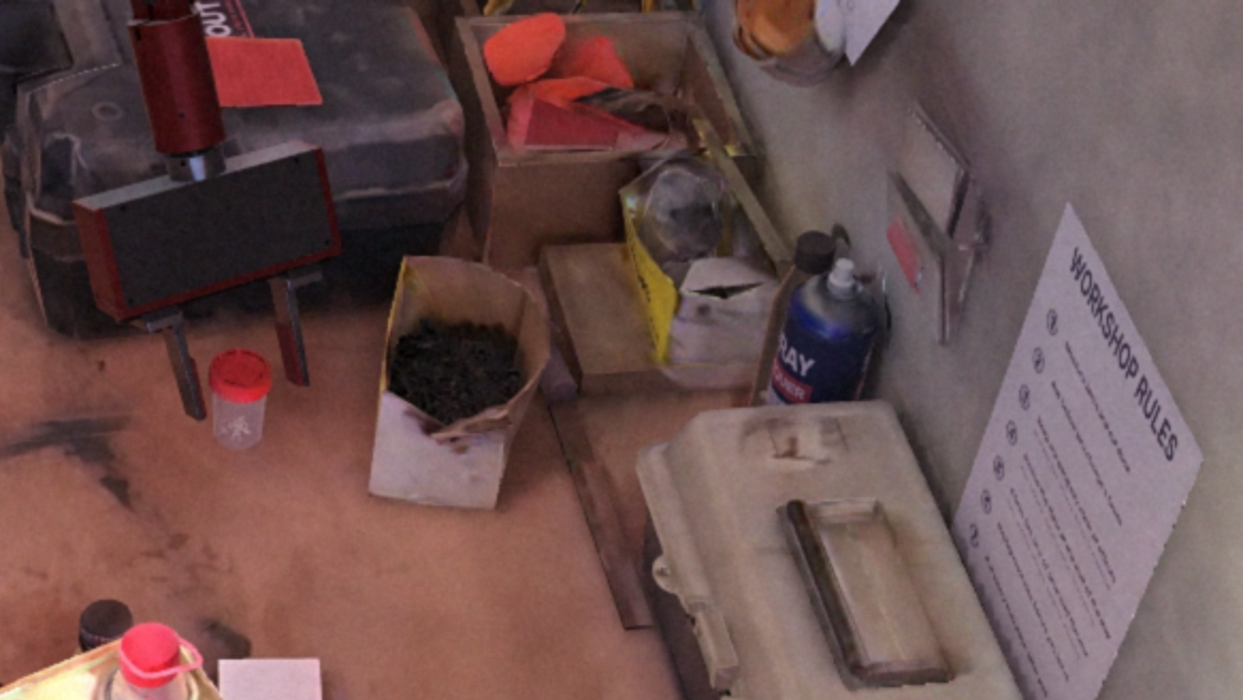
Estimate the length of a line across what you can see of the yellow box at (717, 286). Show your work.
Actual size ≈ 16.8 cm
Opposite edges: (685, 156), (736, 360)
Size in pixels = √((736 - 685)² + (360 - 156)²) = 210 px
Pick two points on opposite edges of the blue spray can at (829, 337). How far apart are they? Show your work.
Actual size ≈ 6.4 cm
Opposite edges: (782, 326), (871, 347)
Size in pixels = √((871 - 782)² + (347 - 326)²) = 91 px
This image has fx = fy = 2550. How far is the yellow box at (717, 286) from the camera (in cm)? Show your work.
Distance from the camera = focal length × actual size / size in pixels = 2550 × 16.8 / 210 = 204.0 cm
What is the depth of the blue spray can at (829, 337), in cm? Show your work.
Distance from the camera = focal length × actual size / size in pixels = 2550 × 6.4 / 91 = 179.3 cm
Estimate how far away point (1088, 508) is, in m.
1.488
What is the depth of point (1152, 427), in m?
1.403
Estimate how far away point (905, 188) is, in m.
1.726
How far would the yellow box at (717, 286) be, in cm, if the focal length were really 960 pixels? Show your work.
Distance from the camera = focal length × actual size / size in pixels = 960 × 16.8 / 210 = 76.8 cm
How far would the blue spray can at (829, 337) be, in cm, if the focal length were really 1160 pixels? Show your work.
Distance from the camera = focal length × actual size / size in pixels = 1160 × 6.4 / 91 = 81.6 cm
